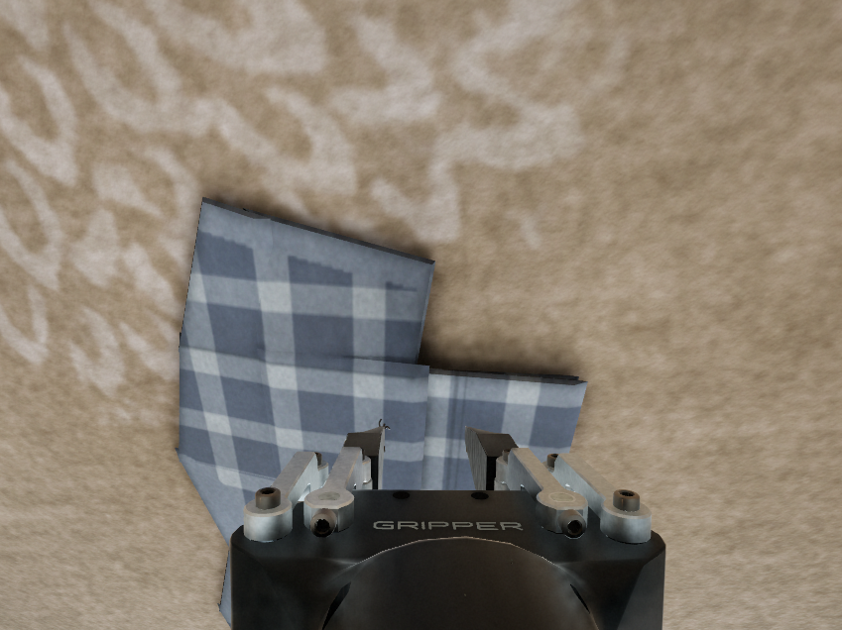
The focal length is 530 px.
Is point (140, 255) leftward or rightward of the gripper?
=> left
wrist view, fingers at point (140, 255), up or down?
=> up
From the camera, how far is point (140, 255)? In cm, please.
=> 23.2
